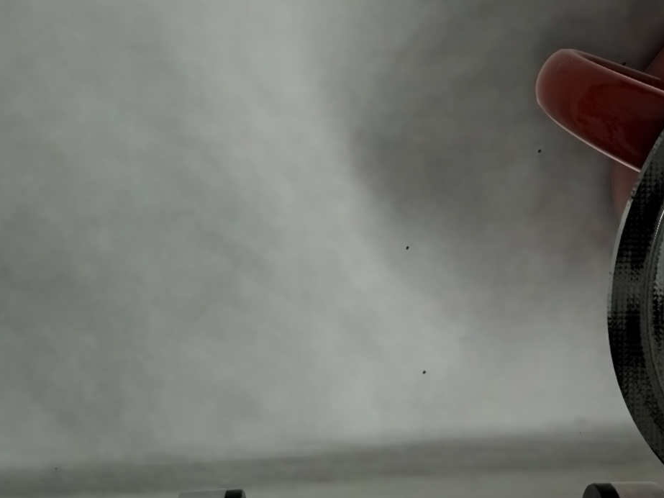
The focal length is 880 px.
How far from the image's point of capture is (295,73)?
20.0 cm

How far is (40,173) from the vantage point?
210mm

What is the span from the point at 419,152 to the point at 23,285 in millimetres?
105

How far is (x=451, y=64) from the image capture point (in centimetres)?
19.8

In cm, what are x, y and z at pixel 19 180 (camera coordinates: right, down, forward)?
(-7.6, -1.6, 21.1)

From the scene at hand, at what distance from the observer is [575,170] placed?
0.21 meters

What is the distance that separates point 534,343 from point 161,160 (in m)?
0.10

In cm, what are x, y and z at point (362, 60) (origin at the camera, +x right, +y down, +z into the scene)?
(0.7, -4.3, 19.8)

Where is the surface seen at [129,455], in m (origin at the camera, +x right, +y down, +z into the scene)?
(-0.055, 0.056, 0.239)

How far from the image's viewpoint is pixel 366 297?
220mm

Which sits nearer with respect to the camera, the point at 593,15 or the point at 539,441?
the point at 593,15

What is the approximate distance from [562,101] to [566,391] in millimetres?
101

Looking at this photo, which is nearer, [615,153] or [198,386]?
[615,153]

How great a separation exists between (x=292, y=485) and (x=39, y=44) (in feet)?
0.42

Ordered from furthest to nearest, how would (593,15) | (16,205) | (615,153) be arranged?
(16,205) → (593,15) → (615,153)

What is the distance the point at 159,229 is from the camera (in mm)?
215

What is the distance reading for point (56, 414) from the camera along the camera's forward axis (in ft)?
0.77

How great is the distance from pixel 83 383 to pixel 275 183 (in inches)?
2.98

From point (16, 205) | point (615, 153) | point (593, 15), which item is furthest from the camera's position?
point (16, 205)

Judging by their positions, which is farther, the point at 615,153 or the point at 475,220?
the point at 475,220

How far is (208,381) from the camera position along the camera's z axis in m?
0.23

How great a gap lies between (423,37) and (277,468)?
11.9 cm

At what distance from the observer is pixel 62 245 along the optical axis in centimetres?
21.7
